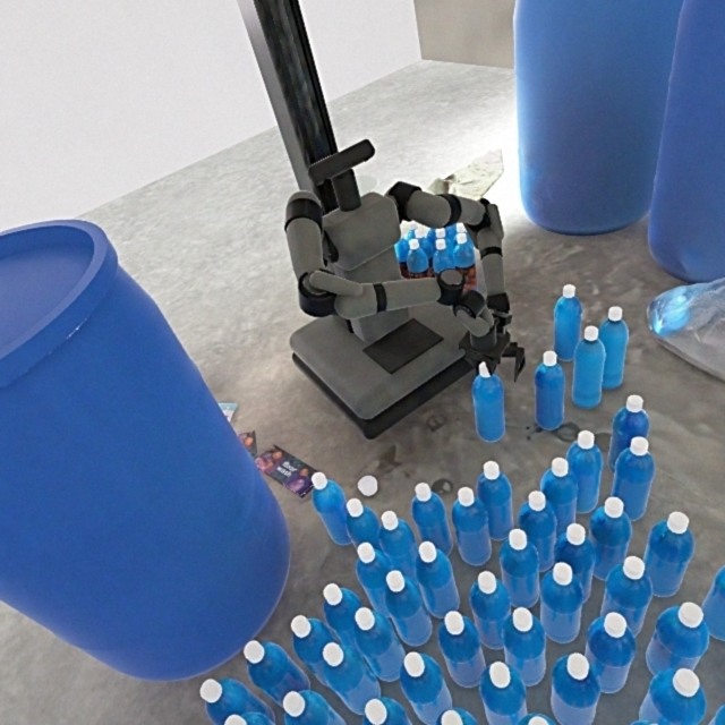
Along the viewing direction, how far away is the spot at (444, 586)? It's about 41.4 in away.
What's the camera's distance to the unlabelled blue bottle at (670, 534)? 38.0 in from the camera.
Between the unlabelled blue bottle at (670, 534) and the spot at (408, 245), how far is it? Estimated: 51.3 in.
